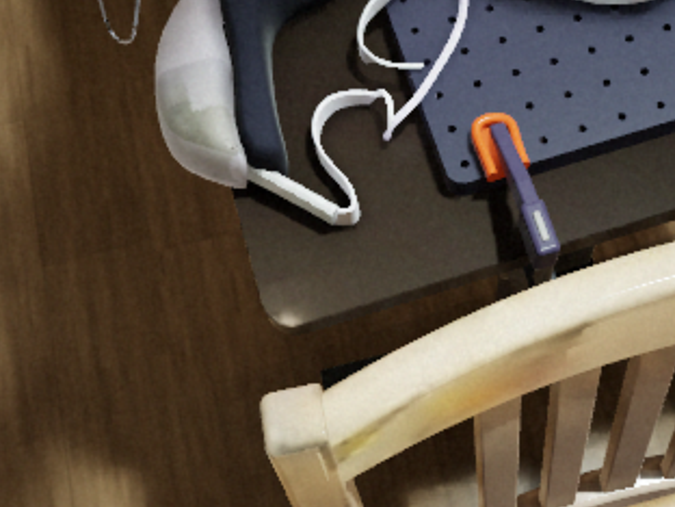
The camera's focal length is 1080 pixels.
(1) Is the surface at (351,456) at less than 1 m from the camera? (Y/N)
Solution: Y
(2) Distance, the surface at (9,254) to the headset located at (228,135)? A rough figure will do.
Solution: approx. 0.9 m
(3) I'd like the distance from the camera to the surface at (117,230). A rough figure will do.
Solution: approx. 1.5 m
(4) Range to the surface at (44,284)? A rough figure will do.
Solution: approx. 1.5 m
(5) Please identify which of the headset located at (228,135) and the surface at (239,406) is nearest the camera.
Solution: the headset located at (228,135)
